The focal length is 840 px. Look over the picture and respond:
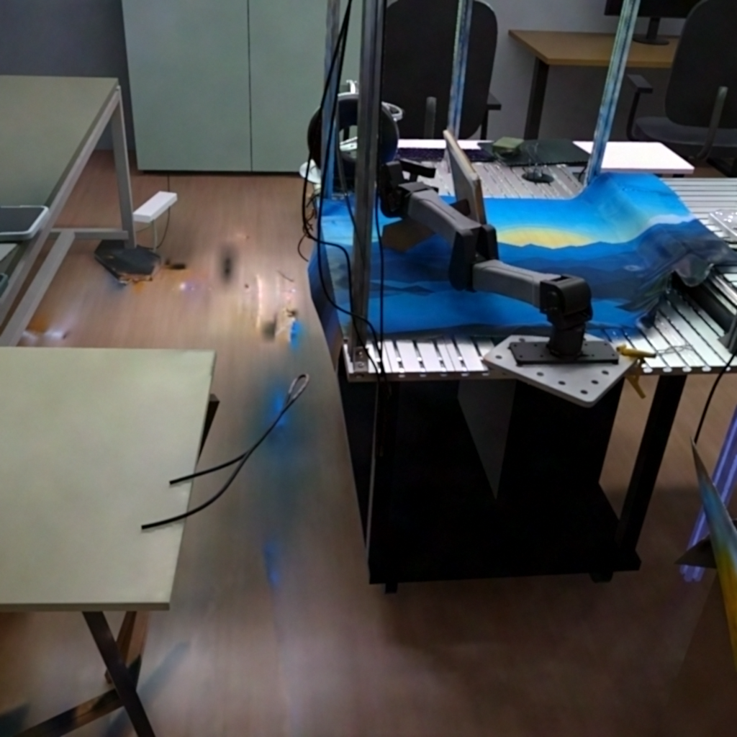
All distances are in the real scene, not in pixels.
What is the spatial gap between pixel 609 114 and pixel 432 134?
1104 mm

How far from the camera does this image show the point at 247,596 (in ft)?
6.64

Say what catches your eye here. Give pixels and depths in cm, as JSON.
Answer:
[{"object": "yellow spring clamp", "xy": [633, 351], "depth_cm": 158.2}]

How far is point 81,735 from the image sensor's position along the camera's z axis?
5.541ft

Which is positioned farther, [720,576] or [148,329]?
[148,329]

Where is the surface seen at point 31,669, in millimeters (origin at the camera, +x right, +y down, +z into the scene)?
(-732, 654, 1816)

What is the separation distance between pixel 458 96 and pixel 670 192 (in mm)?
659

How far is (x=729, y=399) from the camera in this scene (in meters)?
2.90

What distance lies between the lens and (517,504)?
7.110 ft

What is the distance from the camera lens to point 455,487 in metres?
2.21

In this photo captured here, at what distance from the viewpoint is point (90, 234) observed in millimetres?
3557

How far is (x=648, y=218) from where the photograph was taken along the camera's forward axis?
6.829ft

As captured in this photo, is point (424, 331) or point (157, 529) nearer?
point (157, 529)

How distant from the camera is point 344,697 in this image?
1797 millimetres

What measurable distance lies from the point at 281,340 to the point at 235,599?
1.25m

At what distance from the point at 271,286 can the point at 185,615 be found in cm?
174.7

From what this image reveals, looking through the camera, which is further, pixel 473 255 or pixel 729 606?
pixel 473 255

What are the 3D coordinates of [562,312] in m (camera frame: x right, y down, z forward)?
(0.352, -0.102, 1.516)
